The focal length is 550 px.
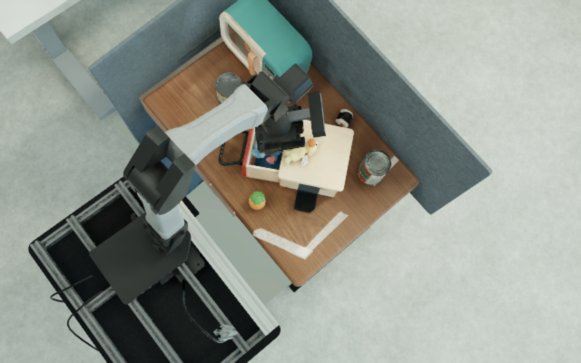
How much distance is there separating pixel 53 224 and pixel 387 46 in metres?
1.404

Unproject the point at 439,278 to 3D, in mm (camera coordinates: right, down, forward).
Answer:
(524, 339, 1921)

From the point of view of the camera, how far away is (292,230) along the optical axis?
1.271m

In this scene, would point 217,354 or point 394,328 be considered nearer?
point 217,354

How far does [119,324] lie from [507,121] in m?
1.596

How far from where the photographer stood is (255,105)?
3.073 ft

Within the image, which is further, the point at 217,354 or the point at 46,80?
the point at 46,80

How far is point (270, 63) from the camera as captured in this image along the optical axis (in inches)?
48.04

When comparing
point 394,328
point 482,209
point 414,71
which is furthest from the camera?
point 414,71

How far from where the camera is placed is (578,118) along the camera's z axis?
6.945ft

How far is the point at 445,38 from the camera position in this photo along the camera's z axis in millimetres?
2176

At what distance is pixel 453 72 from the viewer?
213.8 centimetres

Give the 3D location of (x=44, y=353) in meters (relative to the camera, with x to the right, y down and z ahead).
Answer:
(-0.802, 0.560, 1.780)

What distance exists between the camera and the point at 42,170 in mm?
1940

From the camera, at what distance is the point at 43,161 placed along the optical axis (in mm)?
1948

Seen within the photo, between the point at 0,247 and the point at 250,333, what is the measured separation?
1102 millimetres

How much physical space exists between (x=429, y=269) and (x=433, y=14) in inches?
40.29
